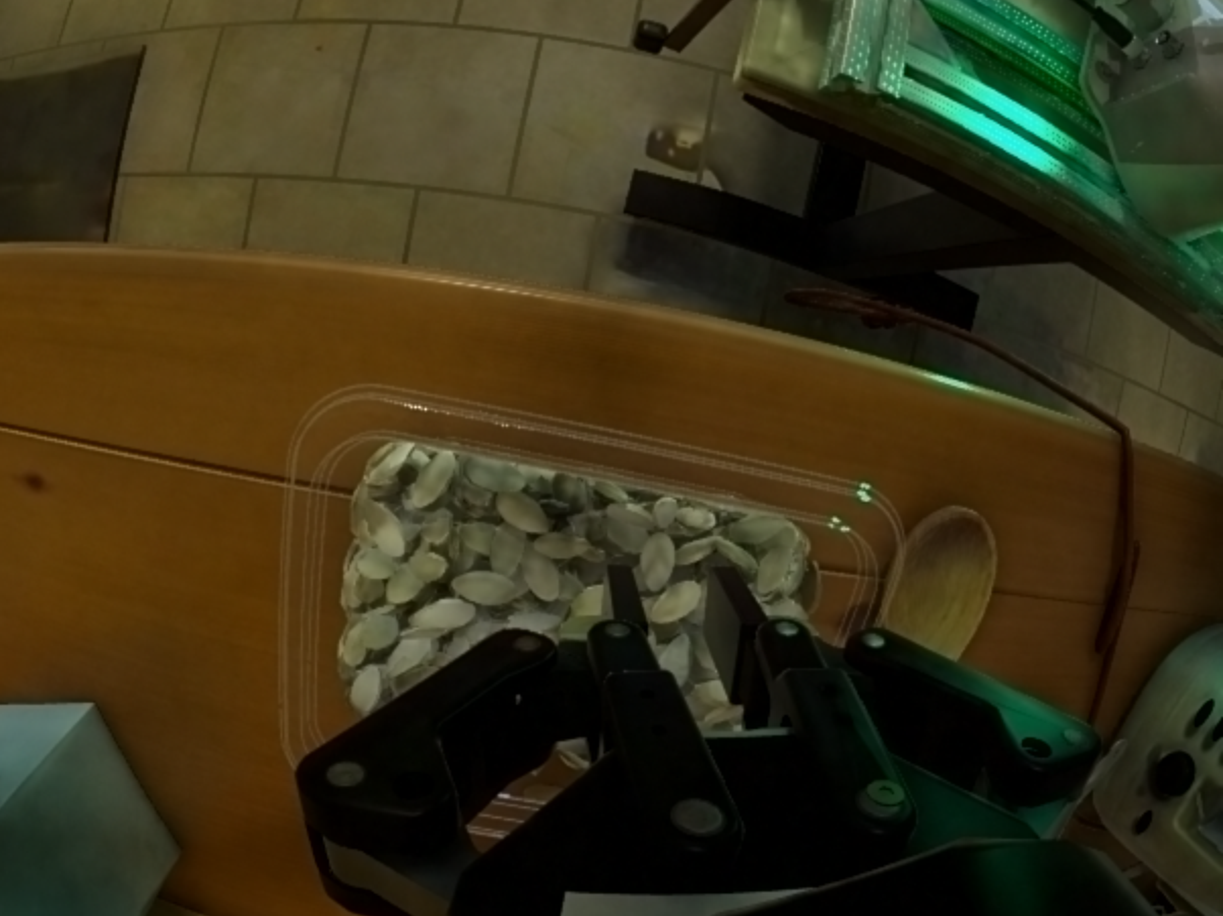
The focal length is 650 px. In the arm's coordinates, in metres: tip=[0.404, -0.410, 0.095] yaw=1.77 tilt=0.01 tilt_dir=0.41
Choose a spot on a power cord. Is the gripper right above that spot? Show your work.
Power cord: at (868, 311)
Going straight down, the gripper lands at: (656, 566)
Offset right in the picture ≈ 0.189 m
Offset up in the picture ≈ 0.089 m
Picture right, in the arm's axes = (cos(yaw), sin(yaw)) = (cos(1.77), sin(1.77)) = (-0.198, 0.980)
Picture up, in the arm's axes = (-sin(yaw), cos(yaw)) = (-0.980, -0.198)
Move = offset right * picture right + offset up * picture up = 0.189 * (-0.198, 0.980) + 0.089 * (-0.980, -0.198) = (-0.125, 0.168) m
Goal = tip + move = (0.404, -0.410) + (-0.125, 0.168) = (0.279, -0.242) m
Distance to move = sqrt((-0.125)^2 + 0.168^2) = 0.209 m
Lined up (within 0.02 m)? 0.209 >= 0.02, so no
